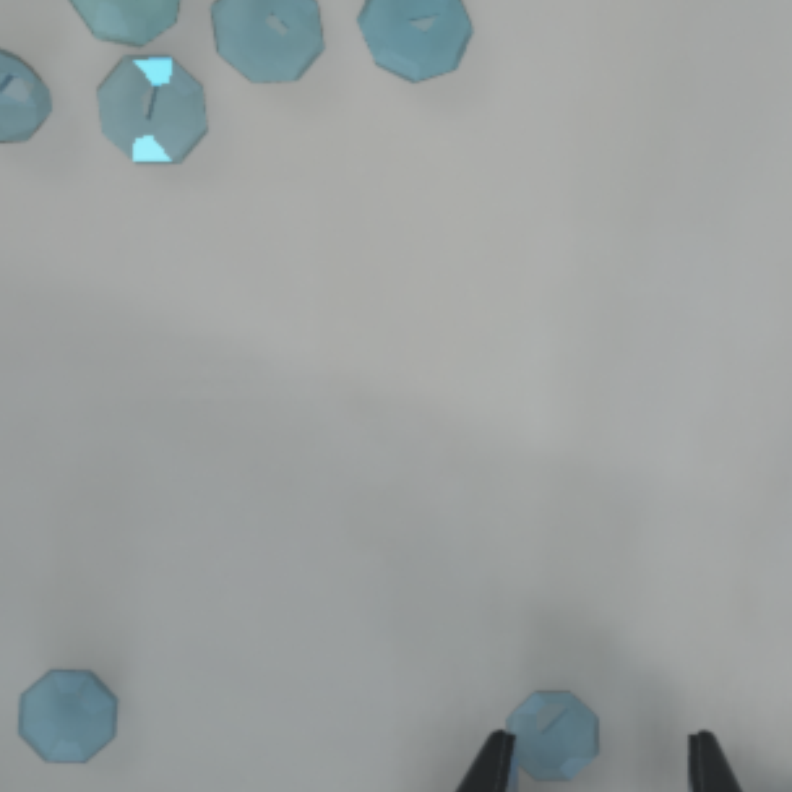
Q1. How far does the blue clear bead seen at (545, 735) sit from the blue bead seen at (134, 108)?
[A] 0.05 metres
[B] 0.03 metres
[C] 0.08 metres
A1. C

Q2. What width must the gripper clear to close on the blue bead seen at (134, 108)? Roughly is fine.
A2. 0.01 metres.

